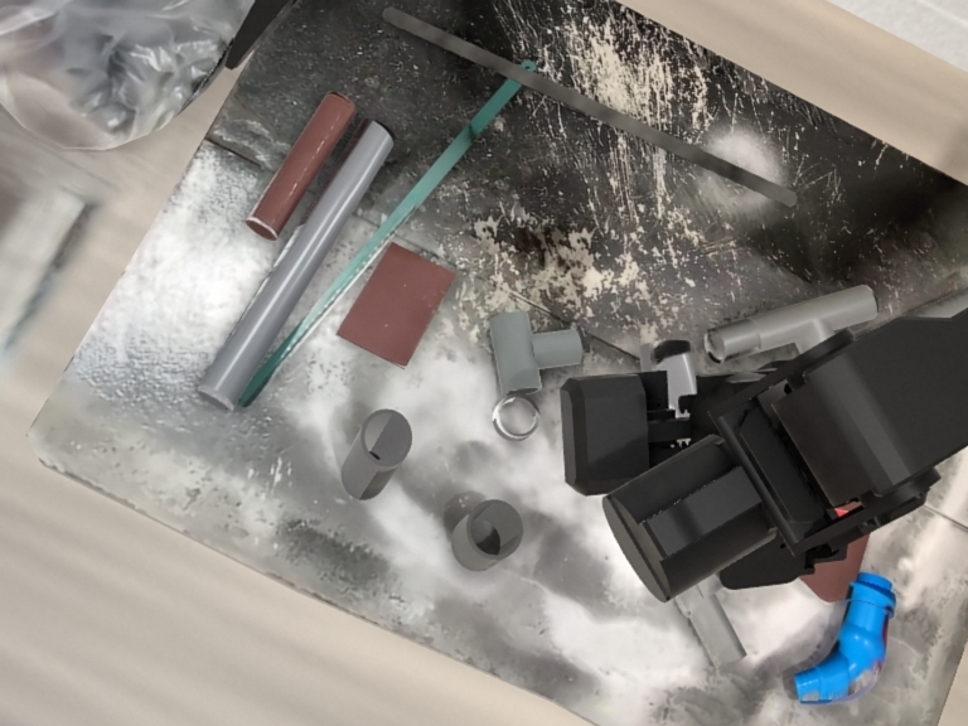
Tell me how wide the reddish-brown rectangular sheet at pixel x=406, y=294 is.
A) 10.1 cm
B) 4.6 cm
C) 22.1 cm
D) 2.1 cm
=> B
Exceeds 4 cm in width: the long grey pipe at pixel x=227, y=362?
A) Yes
B) No
=> B
Can u tell how long the long grey pipe at pixel x=227, y=362 is
A) 43.1 cm
B) 20.7 cm
=> B
What is the longest dimension of the reddish-brown rectangular sheet at pixel x=406, y=294?
A) 7.0 cm
B) 10.3 cm
=> A
